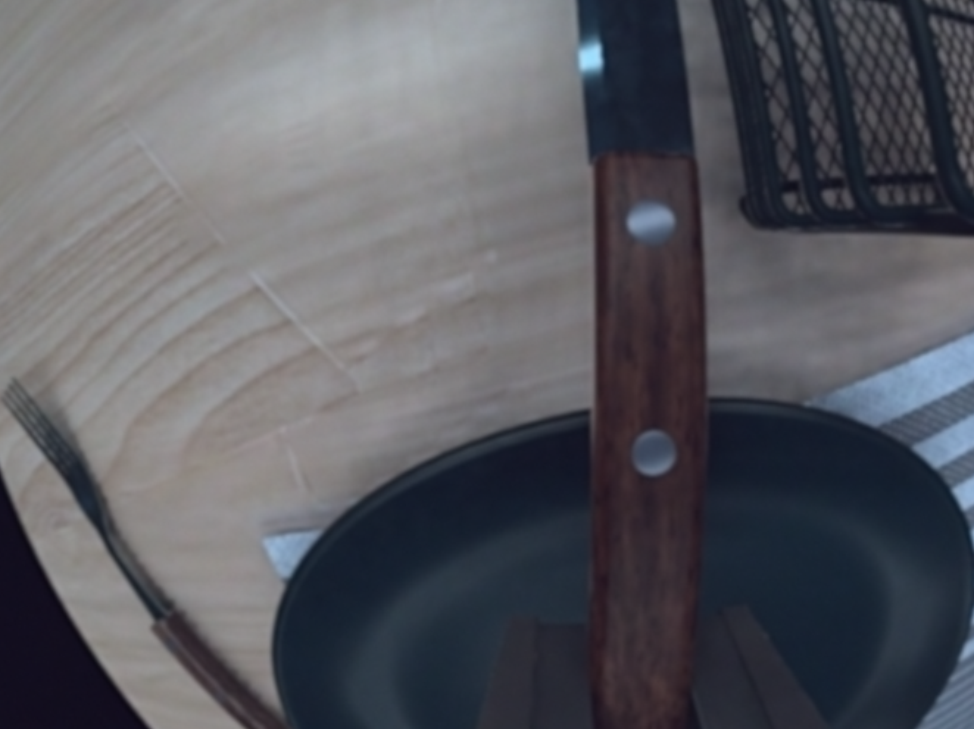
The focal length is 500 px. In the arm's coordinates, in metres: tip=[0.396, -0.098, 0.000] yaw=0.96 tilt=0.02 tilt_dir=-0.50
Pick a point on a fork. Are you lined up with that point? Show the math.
Fork: pixel (211, 672)
Where the gripper would land: (607, 549)
Offset right in the image: about -0.138 m
Offset up in the image: about -0.076 m
Image right, in the arm's axes = (cos(yaw), sin(yaw)) = (cos(0.96), sin(0.96)) = (0.574, 0.819)
Image up, in the arm's axes = (-sin(yaw), cos(yaw)) = (-0.819, 0.574)
Move = offset right * image right + offset up * image up = -0.138 * (0.574, 0.819) + (-0.076) * (-0.819, 0.574) = (-0.017, -0.157) m
Target = tip + move = (0.396, -0.098) + (-0.017, -0.157) = (0.379, -0.255) m
Distance to move = sqrt((-0.017)^2 + (-0.157)^2) = 0.158 m
Lined up (within 0.02 m)? 0.158 >= 0.02, so no
